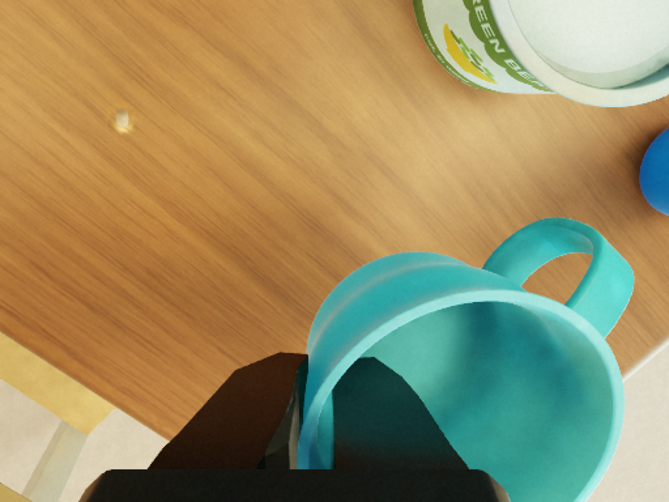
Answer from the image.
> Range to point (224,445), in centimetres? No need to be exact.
7 centimetres
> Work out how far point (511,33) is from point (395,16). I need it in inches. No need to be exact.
2 inches
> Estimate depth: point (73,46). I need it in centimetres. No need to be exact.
15 centimetres
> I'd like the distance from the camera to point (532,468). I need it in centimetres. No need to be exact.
11 centimetres
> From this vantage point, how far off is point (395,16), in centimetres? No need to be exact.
16 centimetres
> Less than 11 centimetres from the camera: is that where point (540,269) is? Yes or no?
no
